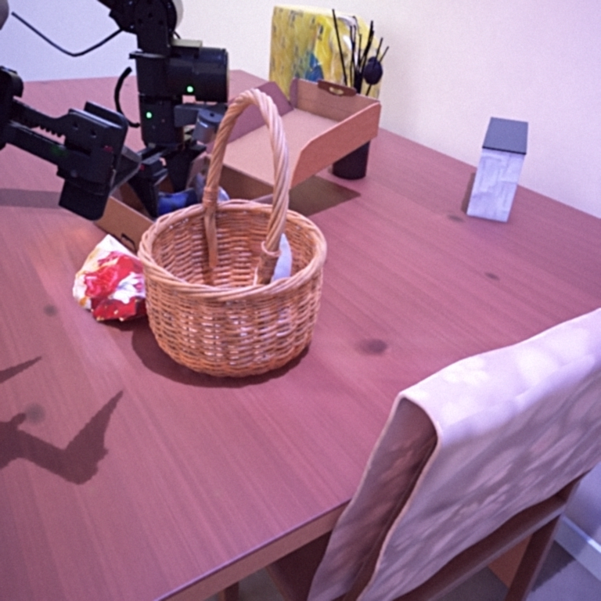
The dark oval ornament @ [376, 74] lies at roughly 900 mm from the camera.
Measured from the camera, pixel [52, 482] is 420 mm away.
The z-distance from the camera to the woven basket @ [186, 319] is 483 mm.
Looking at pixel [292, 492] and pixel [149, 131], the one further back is pixel [149, 131].
